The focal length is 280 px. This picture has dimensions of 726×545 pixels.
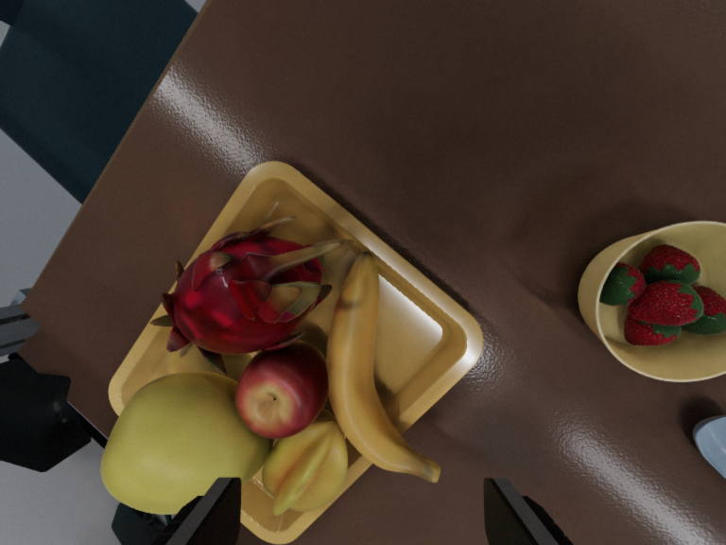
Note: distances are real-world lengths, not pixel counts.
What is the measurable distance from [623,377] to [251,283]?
33.4cm

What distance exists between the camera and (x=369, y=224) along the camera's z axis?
10.85 inches

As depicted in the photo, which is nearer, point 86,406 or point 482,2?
point 482,2

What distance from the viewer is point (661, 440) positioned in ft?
0.870

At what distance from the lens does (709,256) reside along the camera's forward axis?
0.738ft

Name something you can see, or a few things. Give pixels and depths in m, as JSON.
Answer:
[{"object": "red apple", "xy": [283, 391], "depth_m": 0.228}, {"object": "red dragon fruit", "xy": [218, 301], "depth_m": 0.196}, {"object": "yellow banana", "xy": [348, 363], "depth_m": 0.245}, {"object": "red strawberry", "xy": [651, 308], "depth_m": 0.210}]

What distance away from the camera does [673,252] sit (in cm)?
21.7

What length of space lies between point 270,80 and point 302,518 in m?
0.441

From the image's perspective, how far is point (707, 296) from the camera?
0.711ft

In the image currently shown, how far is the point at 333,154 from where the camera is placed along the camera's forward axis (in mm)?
271

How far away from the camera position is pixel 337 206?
0.245m

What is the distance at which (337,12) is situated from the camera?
0.253 meters

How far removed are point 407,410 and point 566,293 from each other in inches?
7.08

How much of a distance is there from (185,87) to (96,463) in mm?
493

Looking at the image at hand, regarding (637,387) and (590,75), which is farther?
(637,387)

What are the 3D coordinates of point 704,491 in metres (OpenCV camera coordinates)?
(0.320, 0.205, 0.266)

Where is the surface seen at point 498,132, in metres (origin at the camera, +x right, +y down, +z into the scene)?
(0.118, -0.122, 0.248)
